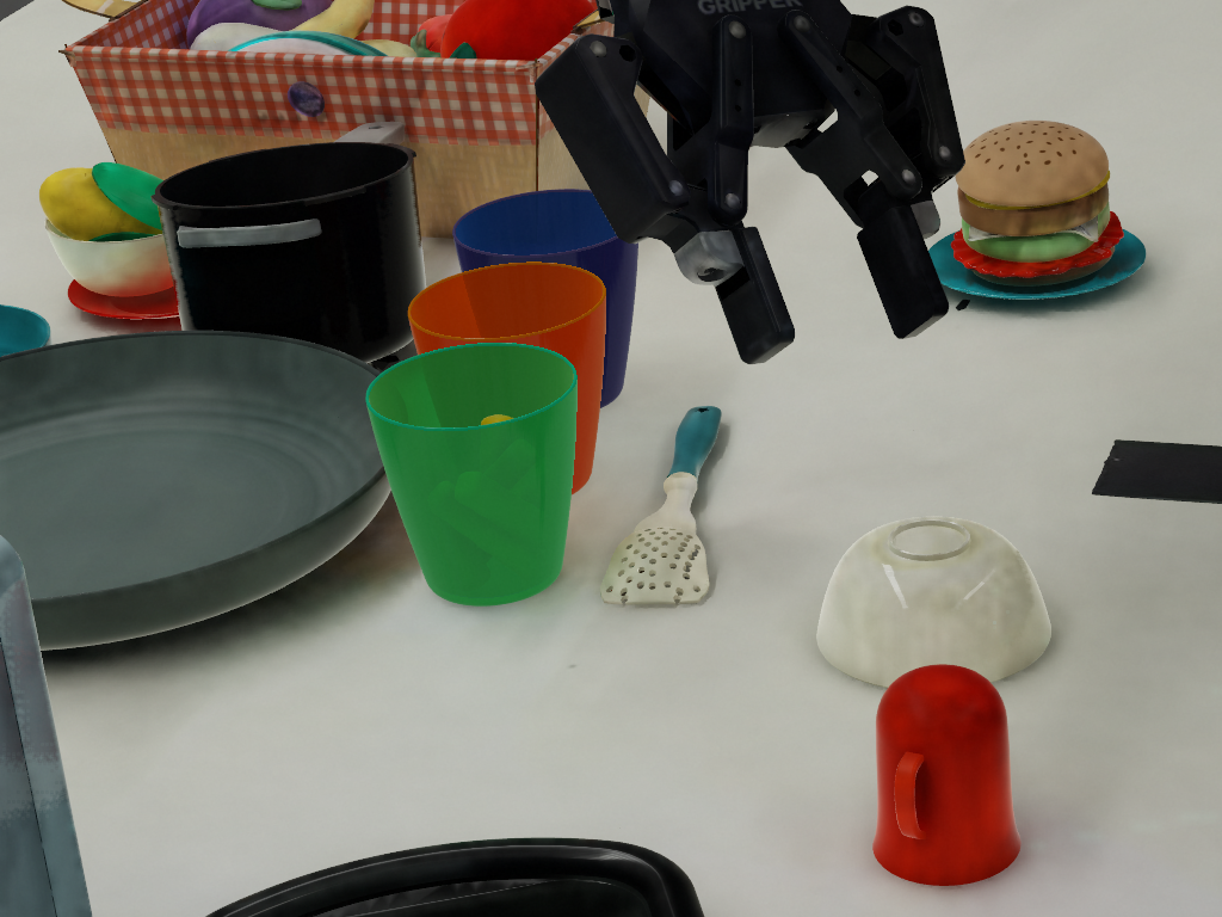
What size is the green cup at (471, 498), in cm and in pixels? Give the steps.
Physical size ≈ 10.0 cm
Opposite edges: (471, 343), (471, 605)
Size in the image = 605 − 343 = 262 px
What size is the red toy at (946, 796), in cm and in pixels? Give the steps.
Physical size ≈ 6.6 cm
Opposite edges: (946, 663), (946, 885)
Size in the image = 885 − 663 = 222 px
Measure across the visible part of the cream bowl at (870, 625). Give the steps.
Physical size ≈ 7.5 cm
Opposite edges: (822, 605), (1041, 595)
Size in the image = √((1041 − 822)² + (605 − 595)²) = 219 px
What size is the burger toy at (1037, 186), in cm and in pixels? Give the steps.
Physical size ≈ 7.3 cm
Opposite edges: (1037, 120), (1037, 285)
Size in the image = 285 − 120 = 165 px
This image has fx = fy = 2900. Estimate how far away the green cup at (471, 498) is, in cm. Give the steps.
Distance = focal length × physical size / size in the image = 2900 × 10.0 / 262 = 110.7 cm
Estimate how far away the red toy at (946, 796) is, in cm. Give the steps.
Distance = focal length × physical size / size in the image = 2900 × 6.6 / 222 = 86.2 cm
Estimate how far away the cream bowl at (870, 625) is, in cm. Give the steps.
Distance = focal length × physical size / size in the image = 2900 × 7.5 / 219 = 99.3 cm
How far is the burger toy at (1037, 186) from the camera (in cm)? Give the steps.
Distance = focal length × physical size / size in the image = 2900 × 7.3 / 165 = 128.3 cm
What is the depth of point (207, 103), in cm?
141.8
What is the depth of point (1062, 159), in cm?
125.9
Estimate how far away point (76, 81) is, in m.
1.72
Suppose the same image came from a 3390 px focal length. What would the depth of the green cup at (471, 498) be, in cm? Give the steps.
Distance = focal length × physical size / size in the image = 3390 × 10.0 / 262 = 129.4 cm
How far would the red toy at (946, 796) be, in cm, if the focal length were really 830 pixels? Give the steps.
Distance = focal length × physical size / size in the image = 830 × 6.6 / 222 = 24.7 cm
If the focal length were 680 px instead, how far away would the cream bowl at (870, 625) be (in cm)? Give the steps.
Distance = focal length × physical size / size in the image = 680 × 7.5 / 219 = 23.3 cm
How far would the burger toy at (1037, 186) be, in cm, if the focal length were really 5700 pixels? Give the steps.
Distance = focal length × physical size / size in the image = 5700 × 7.3 / 165 = 252.2 cm
